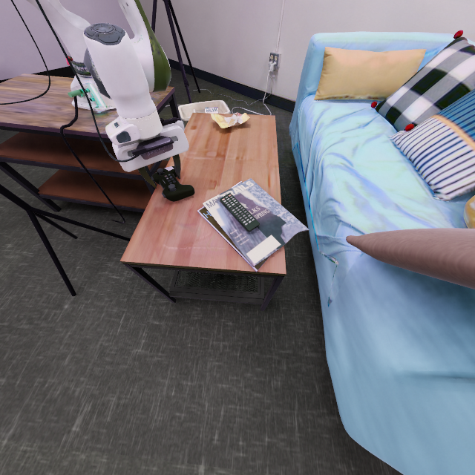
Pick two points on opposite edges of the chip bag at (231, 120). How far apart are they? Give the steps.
Actual size ≈ 16.0 cm
Edges: (215, 121), (248, 120)
Size in pixels = √((248 - 215)² + (121 - 120)²) = 33 px
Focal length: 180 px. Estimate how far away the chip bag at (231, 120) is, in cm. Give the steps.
Depth = focal length × actual size / size in pixels = 180 × 16.0 / 33 = 87.3 cm
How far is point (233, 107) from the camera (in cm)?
205.4
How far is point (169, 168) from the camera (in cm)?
65.0
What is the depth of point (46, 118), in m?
0.71
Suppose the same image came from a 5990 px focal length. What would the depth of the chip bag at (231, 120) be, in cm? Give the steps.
Depth = focal length × actual size / size in pixels = 5990 × 16.0 / 33 = 2904.2 cm
